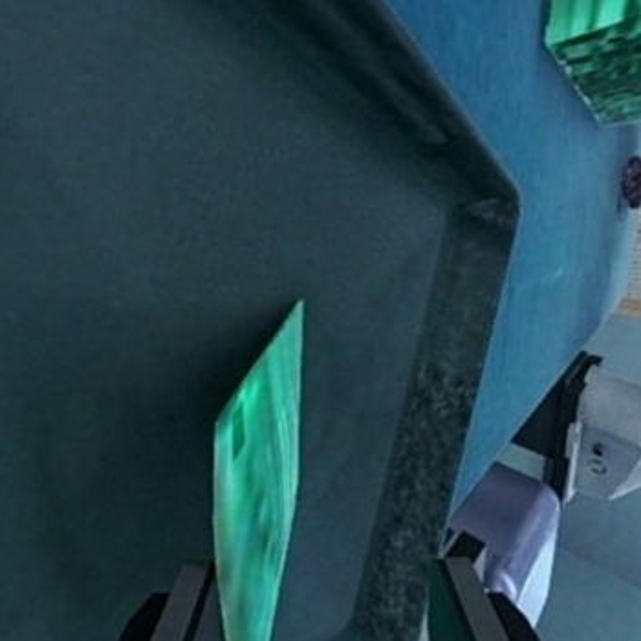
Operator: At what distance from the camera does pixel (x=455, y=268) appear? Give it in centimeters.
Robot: 22 centimeters
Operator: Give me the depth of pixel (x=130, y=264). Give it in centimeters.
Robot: 10 centimeters
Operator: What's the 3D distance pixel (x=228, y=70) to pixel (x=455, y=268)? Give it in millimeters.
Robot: 159 millimeters
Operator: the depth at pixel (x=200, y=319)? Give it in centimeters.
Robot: 12 centimeters
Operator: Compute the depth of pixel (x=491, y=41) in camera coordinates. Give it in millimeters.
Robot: 218 millimeters
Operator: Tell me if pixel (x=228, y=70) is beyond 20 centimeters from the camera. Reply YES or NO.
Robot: NO
